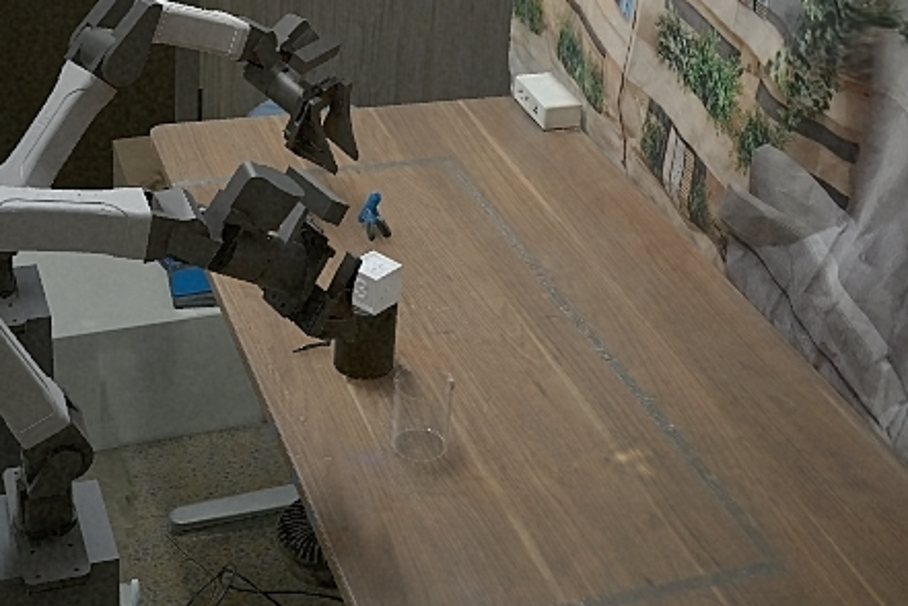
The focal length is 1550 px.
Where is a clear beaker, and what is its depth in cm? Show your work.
Location: (425, 421)
Opposite edges: (420, 461), (424, 365)
Apparent span = √((424 - 420)² + (461 - 365)²) = 96 px
True span ≈ 11.6 cm
Depth = focal length · true span / apparent span = 1550 · 11.6 / 96 = 187.3 cm
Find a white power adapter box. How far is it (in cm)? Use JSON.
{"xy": [544, 102], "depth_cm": 272.6}
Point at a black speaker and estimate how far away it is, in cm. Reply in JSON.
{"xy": [375, 332], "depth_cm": 198.8}
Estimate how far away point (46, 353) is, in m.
2.131
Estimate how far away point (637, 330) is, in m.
2.179
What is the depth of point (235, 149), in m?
2.583
